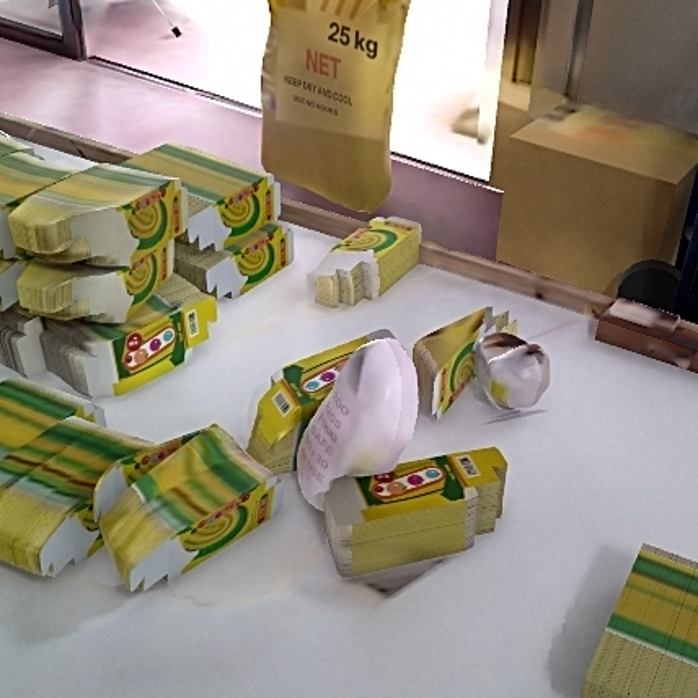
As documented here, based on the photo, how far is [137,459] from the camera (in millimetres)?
965

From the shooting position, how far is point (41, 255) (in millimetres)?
1116

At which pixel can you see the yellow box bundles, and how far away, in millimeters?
(93, 447), 996 millimeters

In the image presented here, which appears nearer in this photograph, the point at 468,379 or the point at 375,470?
the point at 375,470

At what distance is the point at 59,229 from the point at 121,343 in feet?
0.496

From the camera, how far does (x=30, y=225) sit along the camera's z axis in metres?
1.075

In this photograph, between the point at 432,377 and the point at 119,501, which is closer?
the point at 119,501

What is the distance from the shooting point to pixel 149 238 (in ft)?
3.830

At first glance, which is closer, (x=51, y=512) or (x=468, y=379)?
(x=51, y=512)

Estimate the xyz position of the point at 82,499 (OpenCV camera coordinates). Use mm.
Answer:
(-245, 140, 932)

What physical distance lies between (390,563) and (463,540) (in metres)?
0.078

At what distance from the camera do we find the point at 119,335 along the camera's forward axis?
1162 millimetres

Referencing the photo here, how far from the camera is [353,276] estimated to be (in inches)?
53.23

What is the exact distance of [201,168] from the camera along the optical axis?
1.382 m

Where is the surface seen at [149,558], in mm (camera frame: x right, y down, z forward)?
(-176, 186, 883)

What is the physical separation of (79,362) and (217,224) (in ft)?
0.900

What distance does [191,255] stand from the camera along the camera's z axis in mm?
1333

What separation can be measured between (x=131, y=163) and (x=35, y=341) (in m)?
0.314
